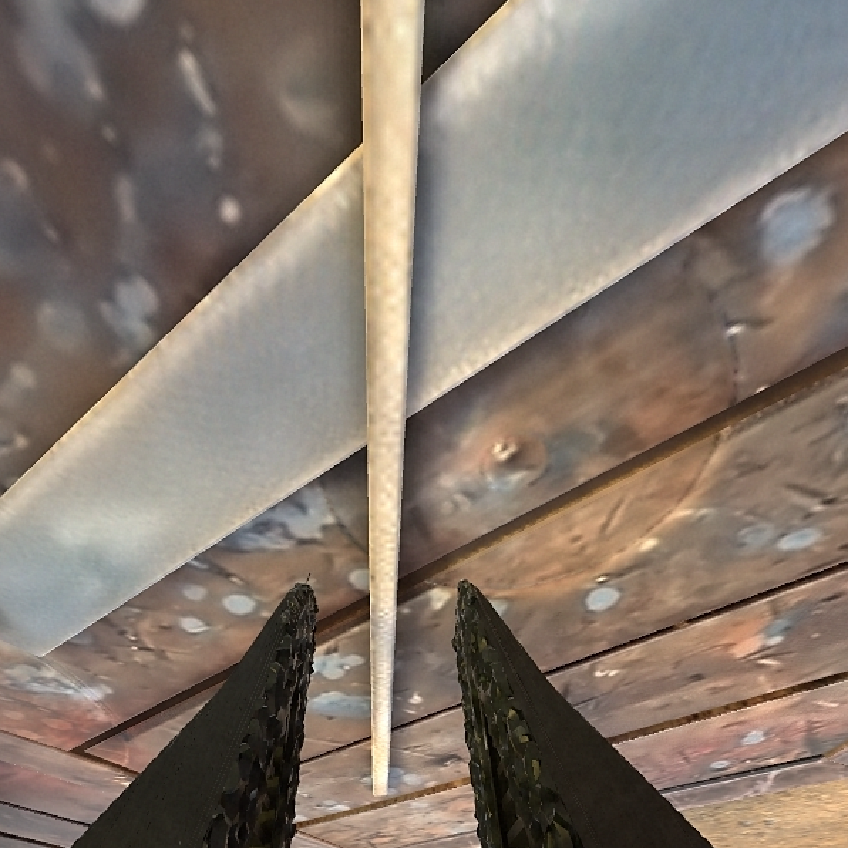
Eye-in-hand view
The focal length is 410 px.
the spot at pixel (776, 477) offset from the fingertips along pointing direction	2 centimetres
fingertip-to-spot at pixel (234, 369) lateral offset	3 centimetres to the left
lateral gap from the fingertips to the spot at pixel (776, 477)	10 centimetres to the right
